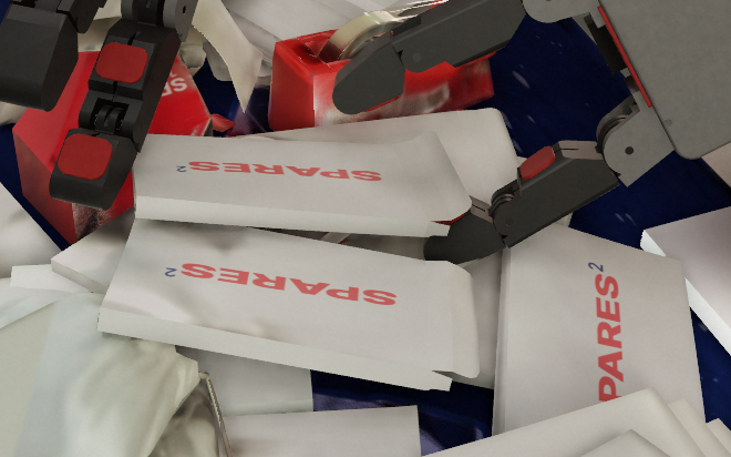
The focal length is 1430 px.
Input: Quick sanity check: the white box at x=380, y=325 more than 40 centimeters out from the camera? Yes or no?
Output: Yes.
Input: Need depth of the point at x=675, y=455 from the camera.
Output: 77.5 centimeters.
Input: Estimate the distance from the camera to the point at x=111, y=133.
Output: 97.5 centimeters.
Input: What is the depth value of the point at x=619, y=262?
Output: 104.3 centimeters.
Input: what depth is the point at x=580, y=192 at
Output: 98.5 centimeters.
